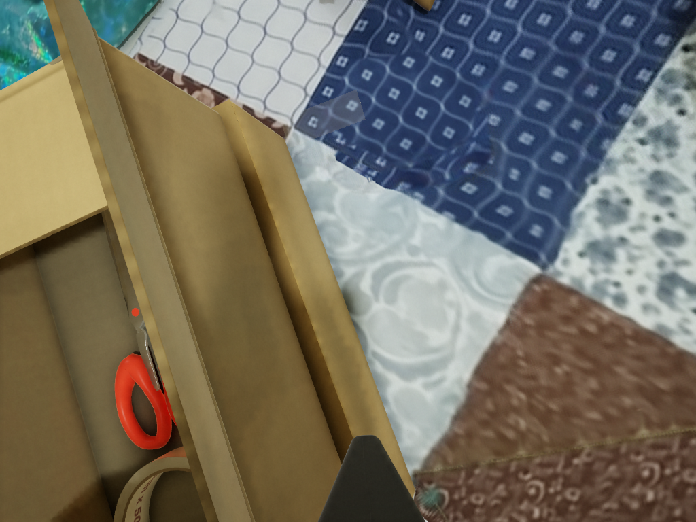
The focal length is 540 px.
Input: Give the depth of the spot at (585, 470) relative to the camera. Use centimetres. A rough figure will do. Answer in JSON.
Output: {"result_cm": 34}
Input: Looking at this photo, would you say the spot at (90, 382) is nearer to the camera than the spot at (338, 142)? Answer in JSON.
Output: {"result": true}
Input: i need the depth for the spot at (350, 318)
Use centimetres. A rough figure will do. Answer in JSON.
Output: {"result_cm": 38}
Input: Give me the depth of the spot at (508, 13). Use centimetres. A rough figure will do. Answer in JSON.
Output: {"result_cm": 36}
